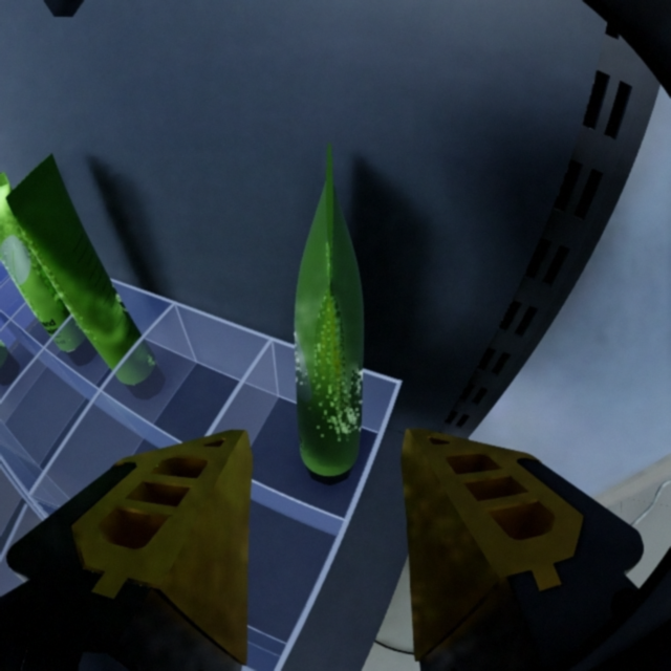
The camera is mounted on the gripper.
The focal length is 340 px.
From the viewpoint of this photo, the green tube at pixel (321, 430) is ten centimetres away.
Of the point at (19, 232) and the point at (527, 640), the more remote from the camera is the point at (19, 232).
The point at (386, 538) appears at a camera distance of fifteen centimetres.
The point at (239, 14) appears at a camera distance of six centimetres.
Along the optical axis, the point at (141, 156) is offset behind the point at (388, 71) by four centimetres.
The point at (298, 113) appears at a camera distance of eight centimetres.
